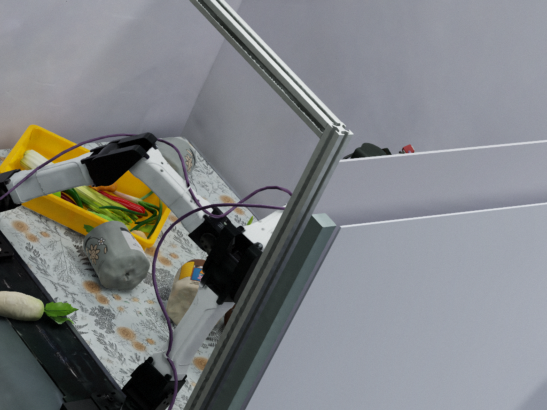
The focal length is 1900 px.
[request] How wide does the gray paper roll @ column 119, row 266 measure, in cm? Answer in JSON.
[reply] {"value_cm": 11}
[request] Can you tell how far the white radish @ column 28, row 304 is from the camera, in cm? Answer in JSON.
[reply] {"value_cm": 380}
